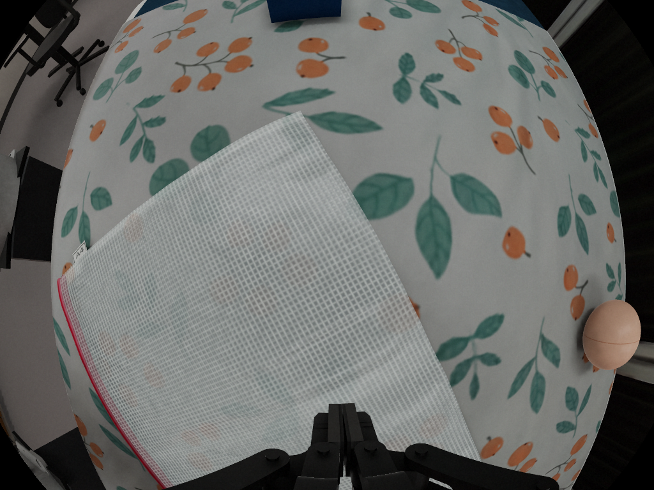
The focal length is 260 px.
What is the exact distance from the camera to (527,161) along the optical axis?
15.3cm

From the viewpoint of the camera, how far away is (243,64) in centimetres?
16.1

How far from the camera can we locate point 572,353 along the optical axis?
13.6cm

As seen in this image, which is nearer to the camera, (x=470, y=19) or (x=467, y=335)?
(x=467, y=335)

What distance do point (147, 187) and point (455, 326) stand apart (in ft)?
0.752

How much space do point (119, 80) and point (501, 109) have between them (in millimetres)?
364

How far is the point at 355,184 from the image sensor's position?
150 mm

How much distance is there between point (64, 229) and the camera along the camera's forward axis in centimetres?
14.8

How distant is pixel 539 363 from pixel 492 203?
13.4cm

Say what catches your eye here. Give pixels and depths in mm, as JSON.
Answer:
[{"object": "peach ball", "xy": [600, 332], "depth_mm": 108}]

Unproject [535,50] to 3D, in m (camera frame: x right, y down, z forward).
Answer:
(0.255, -0.239, 0.172)

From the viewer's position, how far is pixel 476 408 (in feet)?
0.440

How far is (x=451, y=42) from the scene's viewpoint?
0.544 feet

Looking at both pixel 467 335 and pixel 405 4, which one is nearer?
pixel 467 335

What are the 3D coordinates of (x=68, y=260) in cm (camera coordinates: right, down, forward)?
(-22.9, 1.4, 14.5)

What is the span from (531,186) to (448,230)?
0.089 metres

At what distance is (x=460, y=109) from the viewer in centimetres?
15.7
